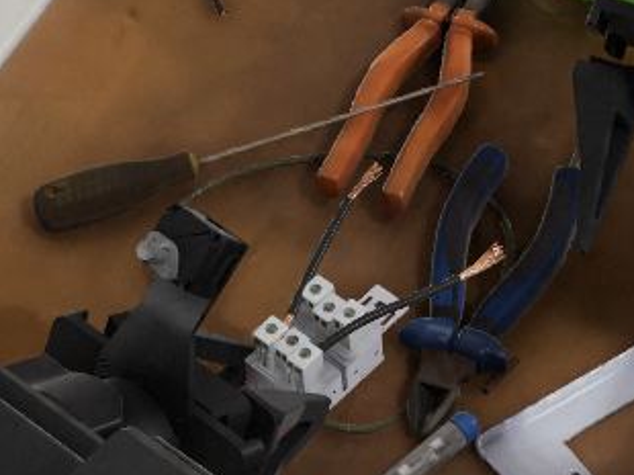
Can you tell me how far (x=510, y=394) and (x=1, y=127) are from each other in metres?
0.298

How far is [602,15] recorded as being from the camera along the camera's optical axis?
1.039 metres

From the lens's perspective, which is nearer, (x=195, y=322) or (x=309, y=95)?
(x=195, y=322)

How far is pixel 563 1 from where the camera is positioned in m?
1.275

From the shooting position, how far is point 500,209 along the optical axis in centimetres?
118.5

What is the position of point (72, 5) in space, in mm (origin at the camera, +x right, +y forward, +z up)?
(-126, 1292, 119)

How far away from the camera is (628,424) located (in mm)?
1109

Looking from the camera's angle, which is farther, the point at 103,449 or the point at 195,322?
the point at 195,322

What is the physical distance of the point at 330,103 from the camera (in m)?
1.239

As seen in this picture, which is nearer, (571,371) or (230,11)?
(571,371)

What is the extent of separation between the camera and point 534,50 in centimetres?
125.4

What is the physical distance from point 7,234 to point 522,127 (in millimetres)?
255

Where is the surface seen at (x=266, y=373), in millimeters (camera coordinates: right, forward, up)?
(-21, 1025, -56)

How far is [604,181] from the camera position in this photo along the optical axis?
1.066 metres

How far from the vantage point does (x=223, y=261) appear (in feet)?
2.994

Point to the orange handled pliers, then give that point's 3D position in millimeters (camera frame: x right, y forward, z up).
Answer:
[448,21], at (65, 1240, 107)

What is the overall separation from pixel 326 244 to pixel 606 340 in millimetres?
167

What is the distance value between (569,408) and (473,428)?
0.047 m

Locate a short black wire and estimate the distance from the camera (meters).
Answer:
(495, 254), 1.028 meters

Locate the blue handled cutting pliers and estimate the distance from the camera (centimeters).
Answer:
(426, 412), 110.8 centimeters
